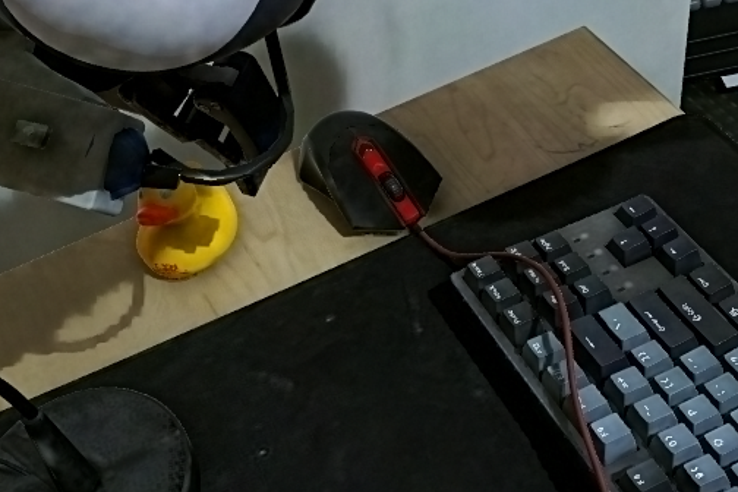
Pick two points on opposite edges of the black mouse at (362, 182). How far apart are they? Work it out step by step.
Real span ≈ 6.7 cm
Endpoints: (338, 209), (407, 137)
Span in the image = √((407 − 338)² + (209 − 137)²) = 100 px
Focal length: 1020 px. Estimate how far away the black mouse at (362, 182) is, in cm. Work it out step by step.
Depth = focal length × real span ÷ span in the image = 1020 × 6.7 ÷ 100 = 68.3 cm
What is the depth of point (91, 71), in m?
0.43
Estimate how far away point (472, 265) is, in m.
0.56
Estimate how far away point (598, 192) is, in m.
0.63
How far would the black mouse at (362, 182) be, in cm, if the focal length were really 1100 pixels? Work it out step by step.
Depth = focal length × real span ÷ span in the image = 1100 × 6.7 ÷ 100 = 73.7 cm
